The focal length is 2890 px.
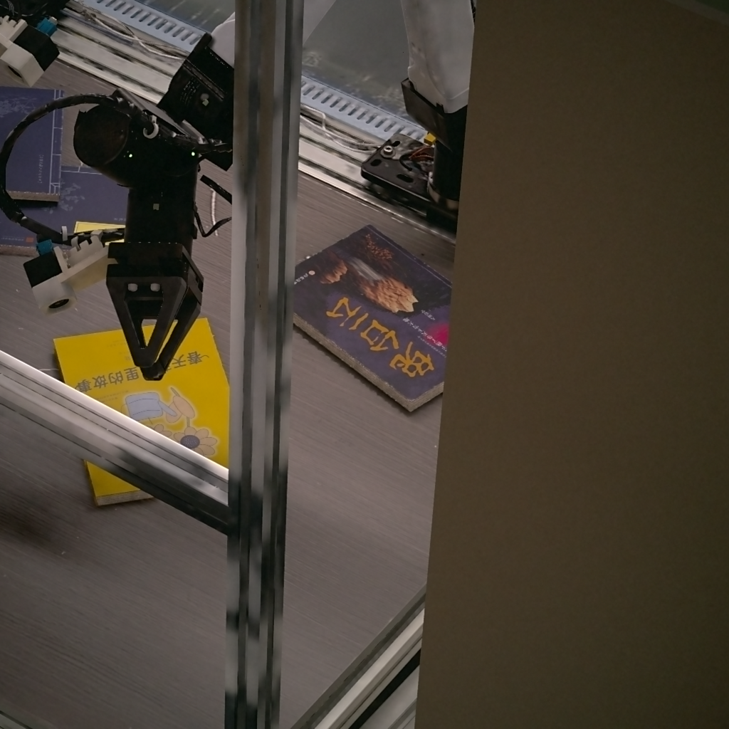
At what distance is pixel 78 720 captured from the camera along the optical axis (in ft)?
7.696

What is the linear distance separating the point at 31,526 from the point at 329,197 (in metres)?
0.529

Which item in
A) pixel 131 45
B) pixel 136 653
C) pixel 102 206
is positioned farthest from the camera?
pixel 131 45

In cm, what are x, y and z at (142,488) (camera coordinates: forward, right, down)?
(200.9, -15.4, 8.6)

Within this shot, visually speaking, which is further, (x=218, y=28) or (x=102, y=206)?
(x=102, y=206)

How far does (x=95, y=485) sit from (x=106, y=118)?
32.3 centimetres

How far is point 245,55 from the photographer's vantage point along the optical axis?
1704mm

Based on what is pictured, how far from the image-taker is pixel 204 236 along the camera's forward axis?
250.7cm

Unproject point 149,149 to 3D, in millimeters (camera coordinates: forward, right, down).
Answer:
(2466, -184, -183)

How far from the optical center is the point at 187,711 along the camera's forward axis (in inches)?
92.77

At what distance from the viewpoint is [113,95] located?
8.080ft

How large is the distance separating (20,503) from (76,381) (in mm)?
151

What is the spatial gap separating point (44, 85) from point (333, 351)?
1.616ft

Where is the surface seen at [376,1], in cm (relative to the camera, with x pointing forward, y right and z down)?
(309.5, 1.3, -38.8)

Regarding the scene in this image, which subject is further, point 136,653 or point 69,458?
point 69,458

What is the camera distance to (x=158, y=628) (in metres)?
2.423

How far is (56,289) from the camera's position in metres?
2.502

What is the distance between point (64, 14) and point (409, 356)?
2.095 feet

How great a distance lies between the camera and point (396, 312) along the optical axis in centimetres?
271.3

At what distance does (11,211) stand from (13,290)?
209mm

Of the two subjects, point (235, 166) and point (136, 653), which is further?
point (136, 653)

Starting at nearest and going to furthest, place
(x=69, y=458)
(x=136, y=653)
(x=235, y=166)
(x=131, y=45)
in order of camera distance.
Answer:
1. (x=235, y=166)
2. (x=136, y=653)
3. (x=69, y=458)
4. (x=131, y=45)

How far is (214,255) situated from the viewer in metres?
2.781
